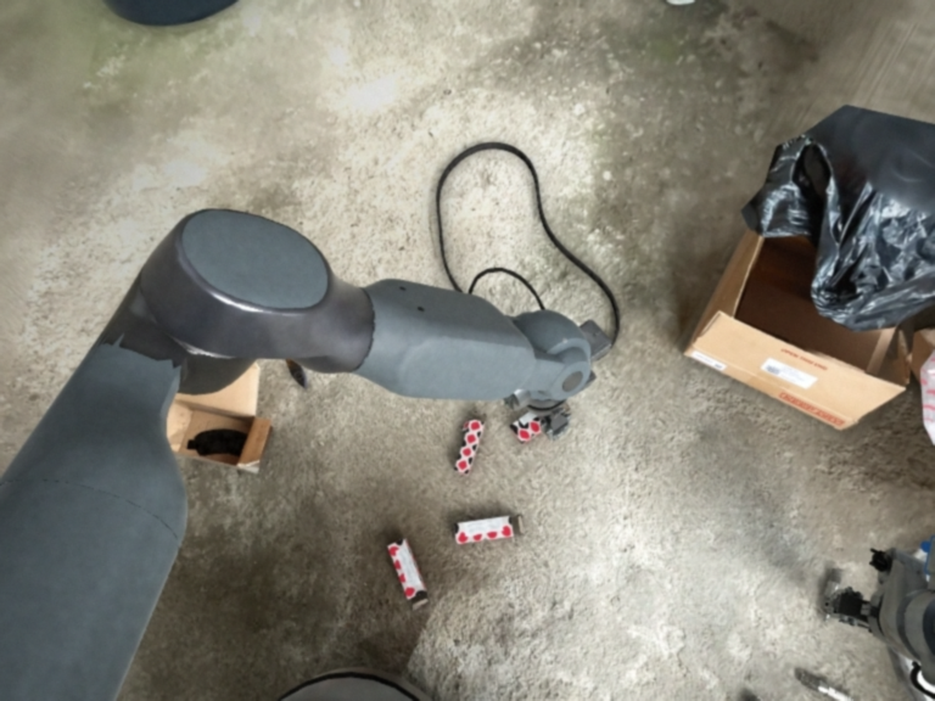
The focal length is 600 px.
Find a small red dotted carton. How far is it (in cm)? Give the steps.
Position in the image: (475, 528)
Edges: (455, 533), (523, 524)
Apparent size = √((523 − 455)² + (533 − 524)²) = 69 px
True size ≈ 10.3 cm
Depth = focal length × true size / apparent size = 600 × 10.3 / 69 = 89.6 cm
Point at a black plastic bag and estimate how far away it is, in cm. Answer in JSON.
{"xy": [878, 188], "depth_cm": 80.5}
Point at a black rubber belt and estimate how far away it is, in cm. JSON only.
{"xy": [502, 146], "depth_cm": 114.3}
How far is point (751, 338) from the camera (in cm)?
82.3
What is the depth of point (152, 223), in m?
1.160
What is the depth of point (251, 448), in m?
0.899
